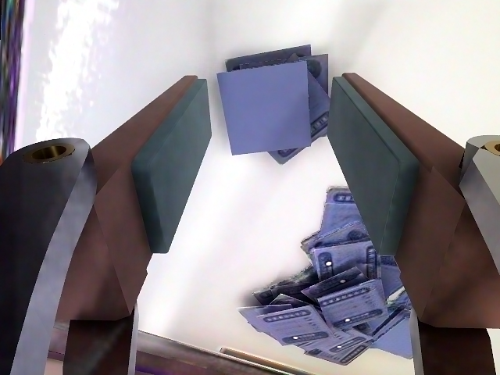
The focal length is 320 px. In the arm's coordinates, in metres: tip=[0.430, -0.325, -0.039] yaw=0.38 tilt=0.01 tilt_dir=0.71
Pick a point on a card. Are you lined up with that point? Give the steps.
Card: pixel (304, 329)
Going straight down, the gripper lands at: (268, 95)
Gap right in the picture ≈ 0.021 m
Gap up in the picture ≈ -0.123 m
Picture right, in the arm's axes = (cos(yaw), sin(yaw)) = (cos(0.38), sin(0.38)) = (0.929, 0.371)
Picture up, in the arm's axes = (-sin(yaw), cos(yaw)) = (-0.371, 0.929)
Move = gap right × picture right + gap up × picture up = 0.021 × (0.929, 0.371) + (-0.123) × (-0.371, 0.929) = (0.065, -0.106) m
Goal = tip + move = (0.430, -0.325) + (0.065, -0.106) = (0.495, -0.431) m
Length of the move = √(0.065² + (-0.106)²) = 0.124 m
Lined up (within 0.02 m)? 0.124 ≥ 0.02, so no
